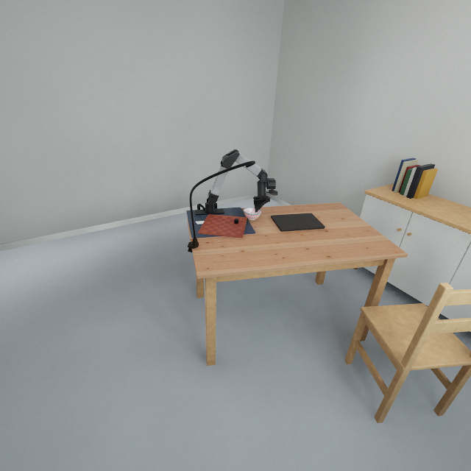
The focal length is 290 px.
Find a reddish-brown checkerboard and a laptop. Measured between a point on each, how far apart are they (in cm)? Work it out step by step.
Reddish-brown checkerboard: at (229, 227), depth ≈ 182.4 cm
Laptop: at (294, 223), depth ≈ 188.9 cm
Offset in the image plane ≈ 42.3 cm
Depth offset = 188.9 − 182.4 = 6.5 cm
Total distance = √(offset in the image plane² + depth offset²) = √(42.3² + 6.5²) = 42.8 cm
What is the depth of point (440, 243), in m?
2.013
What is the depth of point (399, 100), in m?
2.430
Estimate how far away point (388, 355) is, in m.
1.432
